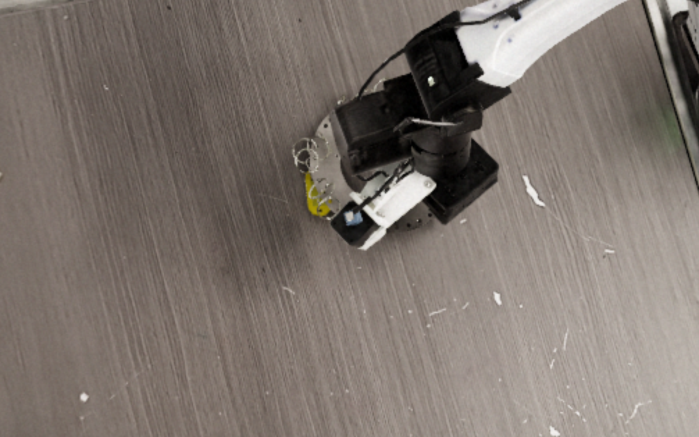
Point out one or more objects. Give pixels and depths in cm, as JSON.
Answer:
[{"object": "flat metal ring", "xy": [323, 155], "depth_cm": 313.8}]

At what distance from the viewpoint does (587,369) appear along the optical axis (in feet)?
10.091

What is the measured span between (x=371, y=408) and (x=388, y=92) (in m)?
0.317

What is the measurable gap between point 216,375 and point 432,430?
202mm

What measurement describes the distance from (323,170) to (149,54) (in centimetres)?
20.2

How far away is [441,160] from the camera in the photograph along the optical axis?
2.963m

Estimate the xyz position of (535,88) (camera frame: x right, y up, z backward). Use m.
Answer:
(0.176, 0.123, -3.187)

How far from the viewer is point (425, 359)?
307.1 cm

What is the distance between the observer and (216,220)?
10.223ft

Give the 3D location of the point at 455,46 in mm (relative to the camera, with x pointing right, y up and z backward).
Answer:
(89, 144, -2838)

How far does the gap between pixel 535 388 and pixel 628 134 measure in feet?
0.895

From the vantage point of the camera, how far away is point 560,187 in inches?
123.91

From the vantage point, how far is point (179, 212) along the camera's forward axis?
3.117 meters

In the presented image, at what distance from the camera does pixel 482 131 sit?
316.6 centimetres

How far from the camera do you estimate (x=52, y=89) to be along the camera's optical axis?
10.368ft
